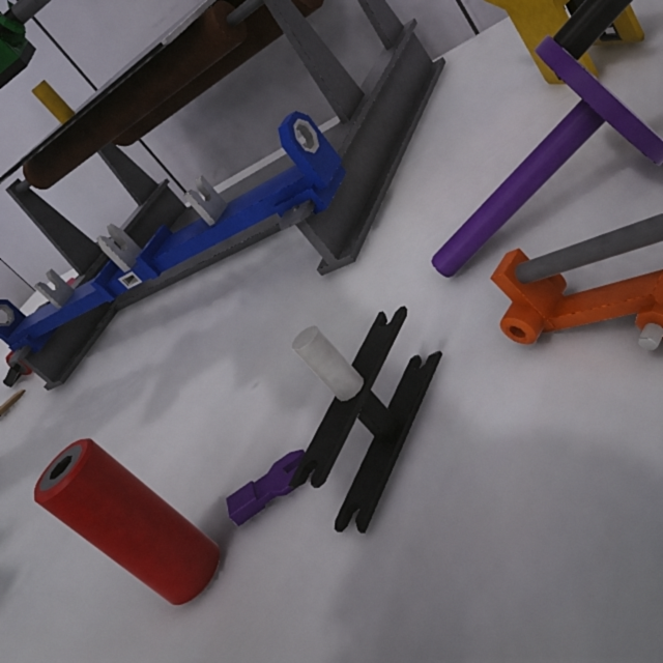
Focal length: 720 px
Okay, the orange mechanical component near (x=540, y=309) versus the wheel near (x=513, y=193): which one's closer to the camera? The orange mechanical component.
distance from camera to the roller near (x=161, y=557)? About 11.2 inches.
Please report the distance between the lens and the surface at (x=196, y=57). About 19.8 inches.
Tell me if the surface at (x=352, y=109) is beyond 36 inches from the camera. Answer yes or no. No.
depth of the surface at (x=69, y=271) About 41.6 inches.
whats closer to the camera the surface at (x=455, y=241) or the surface at (x=176, y=519) The surface at (x=176, y=519).
The surface at (x=346, y=578) — depth? About 9.9 inches.
